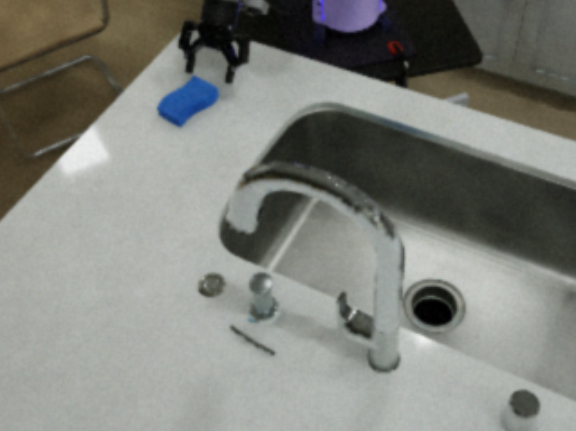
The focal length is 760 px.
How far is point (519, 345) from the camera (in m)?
1.42
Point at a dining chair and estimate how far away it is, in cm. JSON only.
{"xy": [20, 8], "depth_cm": 257.4}
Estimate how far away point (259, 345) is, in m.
1.17
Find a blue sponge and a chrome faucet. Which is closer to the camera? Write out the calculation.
Blue sponge: pixel (183, 101), depth ≈ 151.0 cm
Chrome faucet: pixel (389, 298), depth ≈ 98.7 cm
Comparison: 98.7 < 151.0
Closer to the camera: chrome faucet
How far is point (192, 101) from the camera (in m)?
1.51
